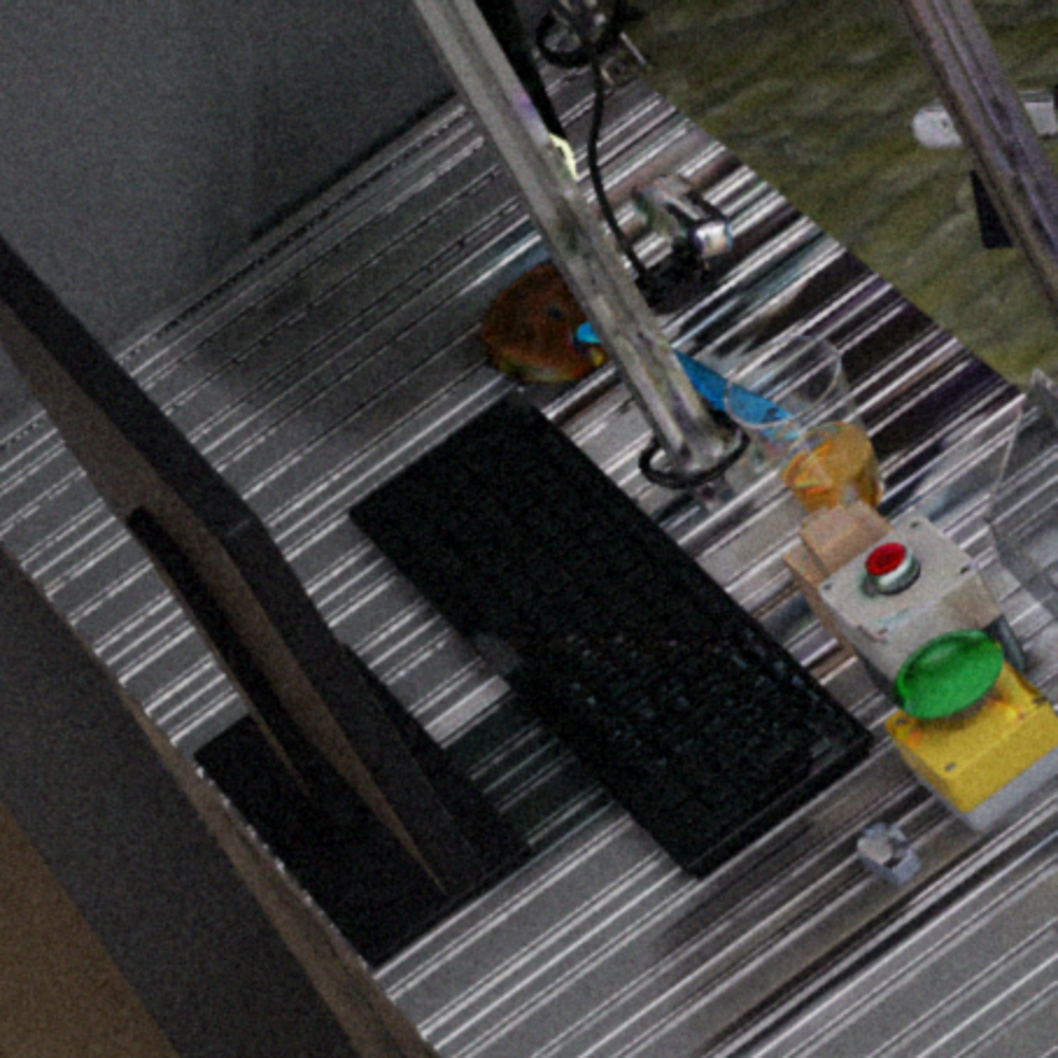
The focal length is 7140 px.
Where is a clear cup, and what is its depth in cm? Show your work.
Location: (786, 415)
Edge pixels: (757, 449), (859, 412)
Apparent size = √((859 − 757)² + (449 − 412)²) = 109 px
Real size ≈ 6.3 cm
Distance from the camera = focal length × real size / apparent size = 7140 × 6.3 / 109 = 412.7 cm
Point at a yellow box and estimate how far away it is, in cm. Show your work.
Location: (961, 744)
Edge pixels: (915, 650), (1027, 796)
Apparent size = √((1027 − 915)² + (796 − 650)²) = 184 px
Real size ≈ 10.1 cm
Distance from the camera = focal length × real size / apparent size = 7140 × 10.1 / 184 = 391.9 cm
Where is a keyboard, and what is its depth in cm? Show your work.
Location: (558, 600)
Edge pixels: (528, 708), (689, 555)
Apparent size = √((689 − 528)² + (708 − 555)²) = 222 px
Real size ≈ 13.4 cm
Distance from the camera = focal length × real size / apparent size = 7140 × 13.4 / 222 = 431.0 cm
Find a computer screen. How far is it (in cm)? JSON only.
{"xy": [443, 844], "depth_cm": 391.8}
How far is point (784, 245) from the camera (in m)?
4.406
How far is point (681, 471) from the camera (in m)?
4.225
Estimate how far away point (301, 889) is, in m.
4.172
